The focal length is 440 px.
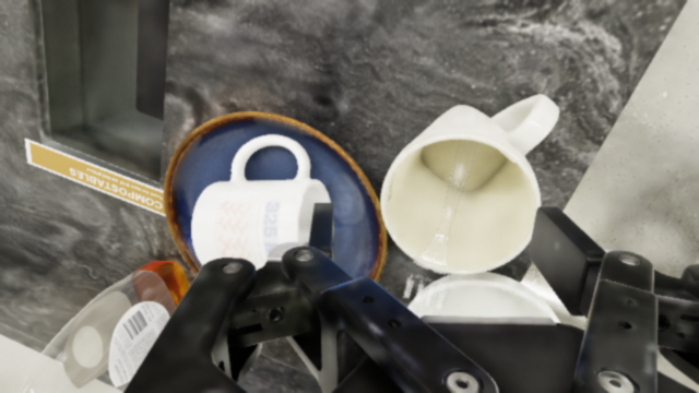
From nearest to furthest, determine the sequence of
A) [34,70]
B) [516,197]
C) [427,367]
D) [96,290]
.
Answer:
[427,367], [516,197], [34,70], [96,290]

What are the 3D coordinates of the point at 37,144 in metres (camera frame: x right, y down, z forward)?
(-0.344, -0.057, 0.488)

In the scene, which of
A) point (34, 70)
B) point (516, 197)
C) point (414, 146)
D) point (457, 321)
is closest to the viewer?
point (457, 321)

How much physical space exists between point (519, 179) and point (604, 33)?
114 mm

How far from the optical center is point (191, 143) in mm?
404

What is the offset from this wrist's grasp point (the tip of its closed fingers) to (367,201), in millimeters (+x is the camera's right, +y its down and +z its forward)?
(-16, -5, 208)

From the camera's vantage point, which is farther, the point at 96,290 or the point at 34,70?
the point at 96,290

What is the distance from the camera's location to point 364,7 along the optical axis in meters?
0.336

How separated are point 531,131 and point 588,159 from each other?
4.90 inches

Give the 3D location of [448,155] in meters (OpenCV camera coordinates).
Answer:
(0.080, -0.033, 0.358)

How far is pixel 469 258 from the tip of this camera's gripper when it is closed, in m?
0.132

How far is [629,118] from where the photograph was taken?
1.458ft

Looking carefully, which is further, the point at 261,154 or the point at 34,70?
the point at 34,70

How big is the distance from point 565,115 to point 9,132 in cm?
56.4

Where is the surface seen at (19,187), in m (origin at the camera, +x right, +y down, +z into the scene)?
(-0.393, -0.011, 0.526)

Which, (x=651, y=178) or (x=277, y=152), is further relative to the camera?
(x=651, y=178)

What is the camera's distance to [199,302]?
0.099m

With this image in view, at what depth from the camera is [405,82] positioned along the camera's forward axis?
0.351m

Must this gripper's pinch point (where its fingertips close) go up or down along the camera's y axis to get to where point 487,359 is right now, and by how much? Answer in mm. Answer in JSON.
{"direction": "down", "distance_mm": 24}

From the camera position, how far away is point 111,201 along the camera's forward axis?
49.3cm

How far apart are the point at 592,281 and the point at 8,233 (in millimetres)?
673

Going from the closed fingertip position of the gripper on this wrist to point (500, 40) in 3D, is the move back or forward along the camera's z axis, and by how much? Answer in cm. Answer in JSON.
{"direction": "forward", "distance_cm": 14.7}

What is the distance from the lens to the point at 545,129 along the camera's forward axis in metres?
0.243

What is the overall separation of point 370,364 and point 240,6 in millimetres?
346

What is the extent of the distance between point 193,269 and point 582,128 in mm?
382

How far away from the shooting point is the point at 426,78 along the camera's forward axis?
0.345 m

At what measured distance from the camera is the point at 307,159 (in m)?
0.371
